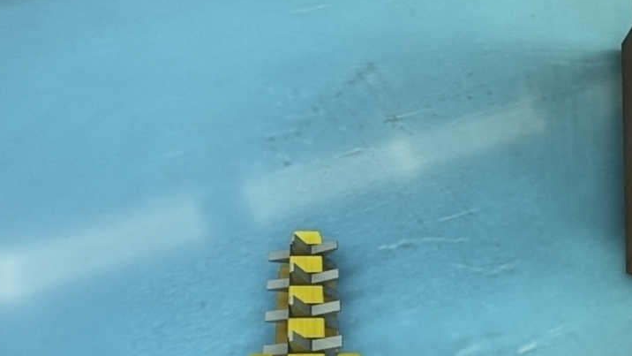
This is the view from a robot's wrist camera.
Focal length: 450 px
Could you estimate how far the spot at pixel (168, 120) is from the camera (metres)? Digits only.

0.209

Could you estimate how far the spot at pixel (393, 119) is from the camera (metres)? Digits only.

0.211

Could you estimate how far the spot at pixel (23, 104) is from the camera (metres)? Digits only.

0.216

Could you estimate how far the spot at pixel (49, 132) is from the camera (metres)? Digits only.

0.204

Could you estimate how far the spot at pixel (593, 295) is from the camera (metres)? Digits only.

0.153

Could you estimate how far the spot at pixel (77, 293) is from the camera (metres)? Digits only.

0.151

